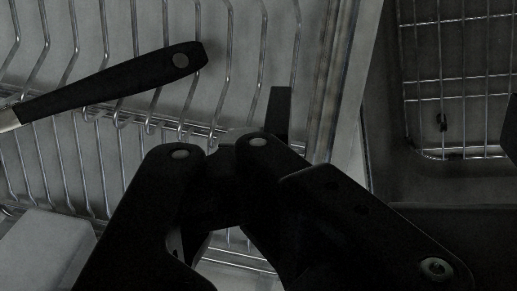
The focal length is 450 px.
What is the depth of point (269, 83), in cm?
35.6
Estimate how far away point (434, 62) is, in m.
0.580
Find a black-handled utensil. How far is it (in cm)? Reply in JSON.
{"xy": [102, 82], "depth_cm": 30.3}
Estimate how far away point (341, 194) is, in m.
0.088
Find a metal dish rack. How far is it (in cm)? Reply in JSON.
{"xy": [324, 106], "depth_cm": 21.7}
